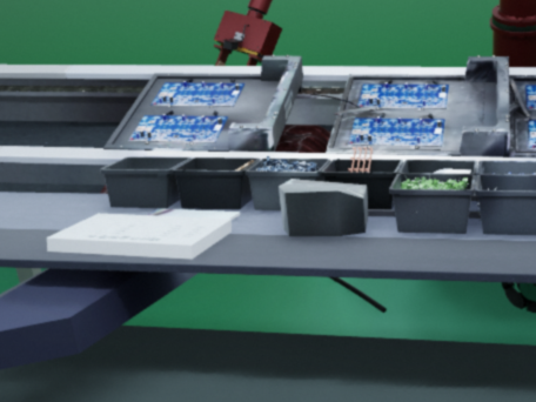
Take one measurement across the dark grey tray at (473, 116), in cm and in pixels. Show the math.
Actual size: about 31.6 cm
Opposite edges: (339, 106), (508, 106)
Size in the image = 508 - 339 = 169 px
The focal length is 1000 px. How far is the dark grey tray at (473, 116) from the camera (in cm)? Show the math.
Distance = focal length * actual size / size in the image = 1000 * 31.6 / 169 = 187.0 cm
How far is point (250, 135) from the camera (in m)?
1.709
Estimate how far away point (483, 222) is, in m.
1.387
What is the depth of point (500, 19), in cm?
233.0
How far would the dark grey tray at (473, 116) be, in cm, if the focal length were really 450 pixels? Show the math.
Distance = focal length * actual size / size in the image = 450 * 31.6 / 169 = 84.1 cm
